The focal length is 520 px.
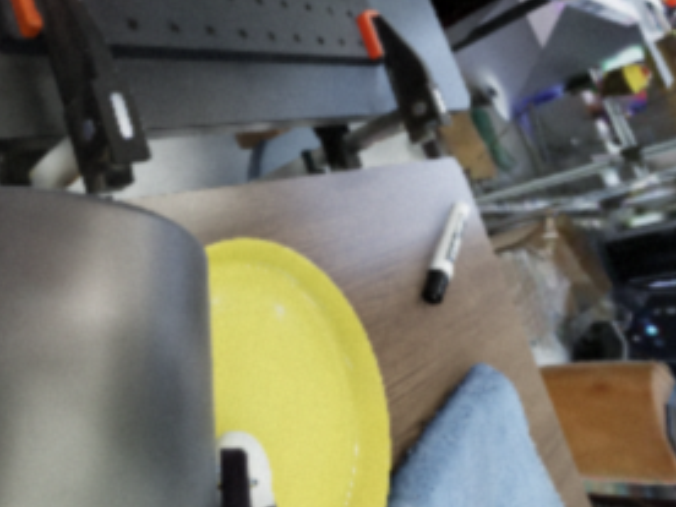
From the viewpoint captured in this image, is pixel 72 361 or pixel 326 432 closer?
pixel 72 361

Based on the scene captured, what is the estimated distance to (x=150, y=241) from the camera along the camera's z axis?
0.359ft

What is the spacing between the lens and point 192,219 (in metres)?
0.280

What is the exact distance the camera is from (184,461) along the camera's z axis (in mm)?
104

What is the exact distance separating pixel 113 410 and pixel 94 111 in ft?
0.385

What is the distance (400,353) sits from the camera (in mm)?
404

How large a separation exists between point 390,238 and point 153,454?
348 mm

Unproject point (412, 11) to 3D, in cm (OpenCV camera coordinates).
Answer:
(6.4, -23.6, 50.4)

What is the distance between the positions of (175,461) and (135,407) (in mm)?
14

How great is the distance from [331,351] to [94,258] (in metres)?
0.252

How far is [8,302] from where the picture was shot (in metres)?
0.086

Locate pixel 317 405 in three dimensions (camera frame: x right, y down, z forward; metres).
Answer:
(-0.019, 0.086, 0.316)

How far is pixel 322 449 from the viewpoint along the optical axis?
0.312m

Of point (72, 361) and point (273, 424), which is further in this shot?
point (273, 424)

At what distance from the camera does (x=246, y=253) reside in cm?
29.0

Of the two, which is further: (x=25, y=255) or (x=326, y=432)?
(x=326, y=432)

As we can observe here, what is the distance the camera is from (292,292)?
12.73 inches

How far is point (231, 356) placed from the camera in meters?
0.274

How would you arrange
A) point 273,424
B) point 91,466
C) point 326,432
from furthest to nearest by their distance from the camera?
point 326,432, point 273,424, point 91,466

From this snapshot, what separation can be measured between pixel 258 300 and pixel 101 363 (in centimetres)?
20.7

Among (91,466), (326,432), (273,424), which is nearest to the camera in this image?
(91,466)

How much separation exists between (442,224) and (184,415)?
42.0 cm

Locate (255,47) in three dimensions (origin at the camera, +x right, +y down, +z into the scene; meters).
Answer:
(-0.051, -0.121, 0.288)
